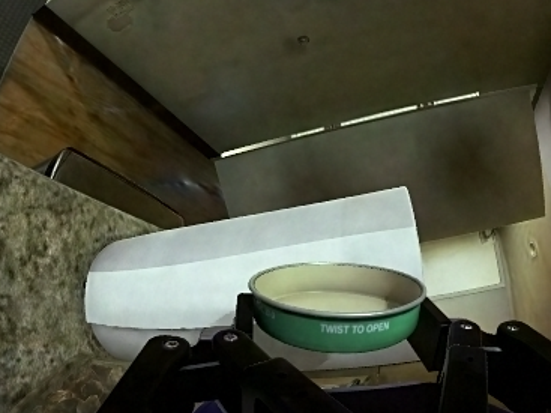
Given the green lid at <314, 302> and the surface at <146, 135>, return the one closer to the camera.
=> The green lid at <314, 302>
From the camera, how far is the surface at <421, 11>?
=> Around 1.38 meters
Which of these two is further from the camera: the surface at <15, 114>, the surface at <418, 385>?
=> The surface at <15, 114>
